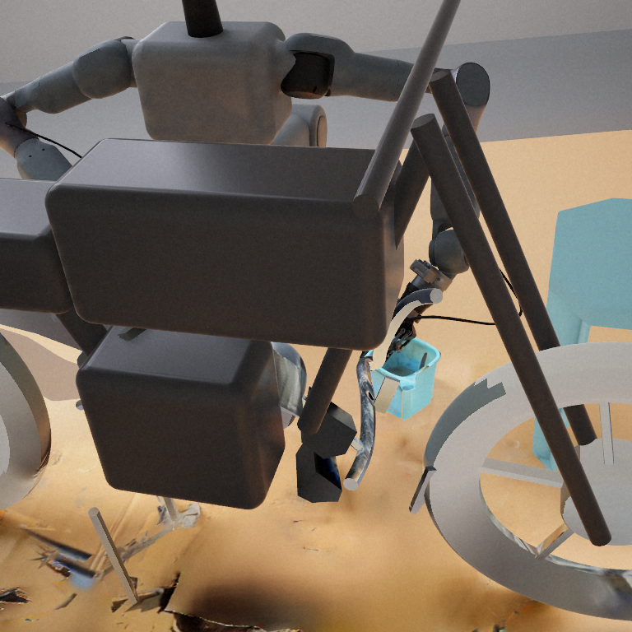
### How far back from the lens is the surface at (629,267)?
About 1.57 m

### How far away from the viewer does the surface at (202,92) sit?
About 1.72 m

### What depth does the camera see the surface at (560,225) at?
About 1.71 m

### camera-to-surface at (298,127) minus camera-to-surface at (31,89)?
About 0.32 m

### What is the direct line distance between the surface at (560,225) and the surface at (298,127)?
About 0.79 m

### What's the camera's distance to the surface at (364,62)?
About 1.72 m

### Measure the surface at (629,267) to the surface at (202,92), straight line.
About 0.91 m

